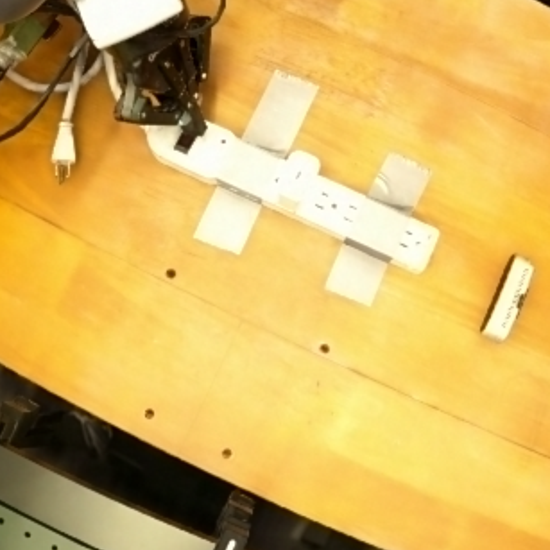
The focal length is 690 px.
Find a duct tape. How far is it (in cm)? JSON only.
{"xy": [384, 215], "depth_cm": 63.2}
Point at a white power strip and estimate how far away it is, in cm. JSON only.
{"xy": [339, 205], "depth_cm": 63.3}
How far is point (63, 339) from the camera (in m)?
0.622
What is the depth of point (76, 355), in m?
0.620
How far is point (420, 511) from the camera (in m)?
0.616
